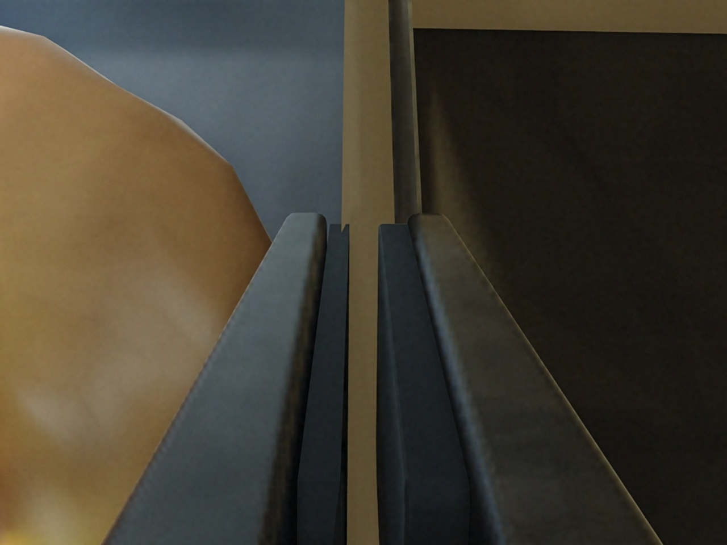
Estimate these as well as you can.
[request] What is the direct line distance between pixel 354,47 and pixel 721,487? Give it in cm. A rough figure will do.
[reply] around 10 cm
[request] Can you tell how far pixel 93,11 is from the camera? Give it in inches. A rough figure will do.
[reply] around 9 in
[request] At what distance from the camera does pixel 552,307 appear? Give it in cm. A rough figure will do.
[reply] around 16 cm
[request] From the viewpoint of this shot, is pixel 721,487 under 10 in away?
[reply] yes
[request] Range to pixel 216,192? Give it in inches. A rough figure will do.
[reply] around 5 in
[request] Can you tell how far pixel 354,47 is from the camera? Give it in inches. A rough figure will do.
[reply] around 4 in
